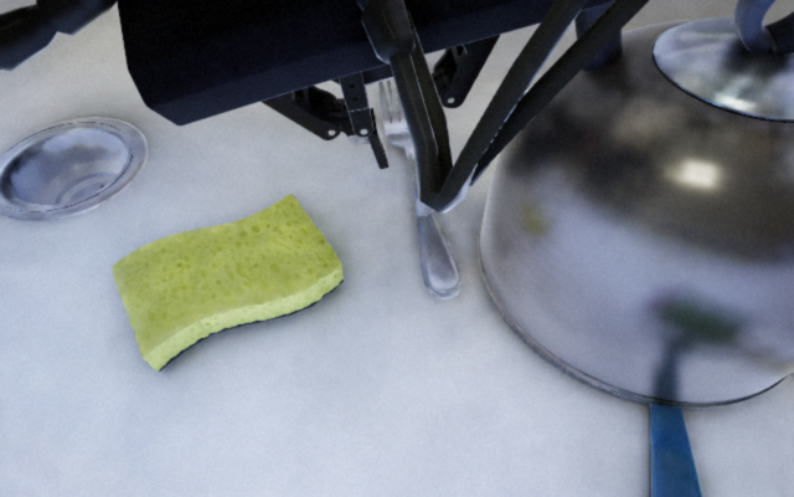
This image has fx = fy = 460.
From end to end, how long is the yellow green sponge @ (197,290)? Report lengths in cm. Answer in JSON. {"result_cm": 11.5}
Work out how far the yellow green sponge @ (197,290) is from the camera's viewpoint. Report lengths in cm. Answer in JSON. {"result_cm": 25.6}
